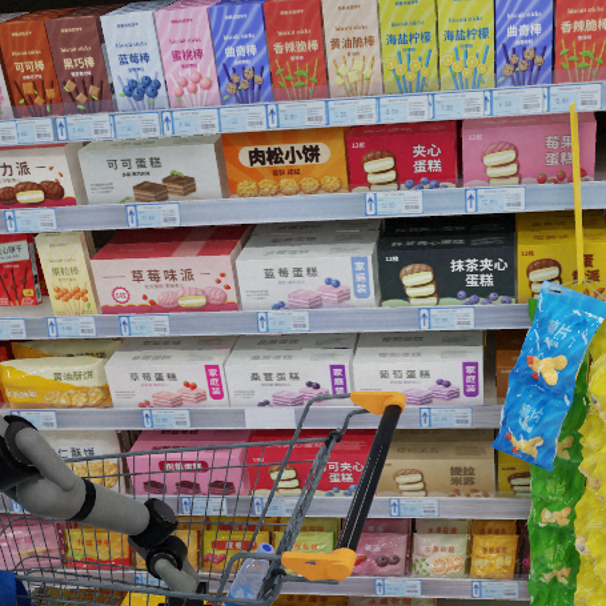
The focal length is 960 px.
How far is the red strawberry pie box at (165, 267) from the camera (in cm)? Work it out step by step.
Real span ≈ 11.2 cm
Edges: (165, 242), (167, 304)
Span in the image = √((167 − 165)² + (304 − 242)²) = 62 px
Depth = focal length × real span / span in the image = 960 × 11.2 / 62 = 173.4 cm
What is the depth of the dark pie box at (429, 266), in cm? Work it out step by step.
Real span ≈ 22.2 cm
Edges: (379, 269), (515, 263)
Span in the image = √((515 − 379)² + (269 − 263)²) = 136 px
Depth = focal length × real span / span in the image = 960 × 22.2 / 136 = 156.7 cm
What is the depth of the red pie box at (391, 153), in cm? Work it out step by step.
Real span ≈ 16.8 cm
Edges: (349, 156), (456, 149)
Span in the image = √((456 − 349)² + (156 − 149)²) = 107 px
Depth = focal length × real span / span in the image = 960 × 16.8 / 107 = 150.7 cm
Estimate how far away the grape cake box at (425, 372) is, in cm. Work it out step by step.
Real span ≈ 22.9 cm
Edges: (352, 372), (483, 372)
Span in the image = 483 − 352 = 131 px
Depth = focal length × real span / span in the image = 960 × 22.9 / 131 = 167.8 cm
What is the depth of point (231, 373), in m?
1.738
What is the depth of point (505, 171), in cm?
148.4
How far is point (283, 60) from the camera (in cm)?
144.8
